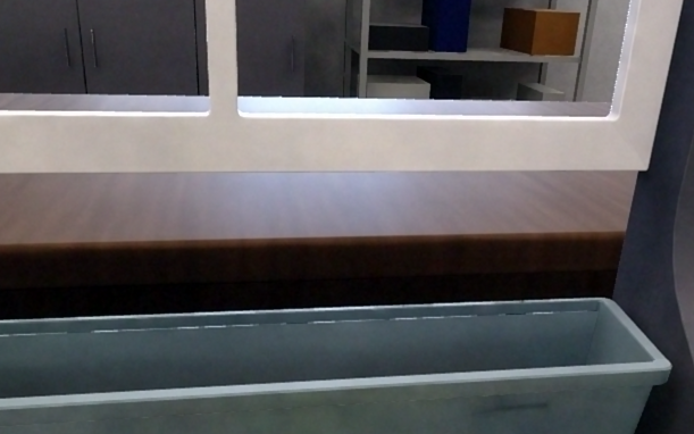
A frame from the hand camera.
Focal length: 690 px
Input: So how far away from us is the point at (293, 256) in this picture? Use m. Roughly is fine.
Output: about 0.36 m
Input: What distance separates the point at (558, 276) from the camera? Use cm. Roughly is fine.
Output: about 41 cm
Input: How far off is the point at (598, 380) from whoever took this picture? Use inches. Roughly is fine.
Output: about 8 in
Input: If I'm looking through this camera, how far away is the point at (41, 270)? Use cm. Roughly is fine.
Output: about 34 cm
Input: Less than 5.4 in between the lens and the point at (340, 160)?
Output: no
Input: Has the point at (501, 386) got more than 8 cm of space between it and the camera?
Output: yes
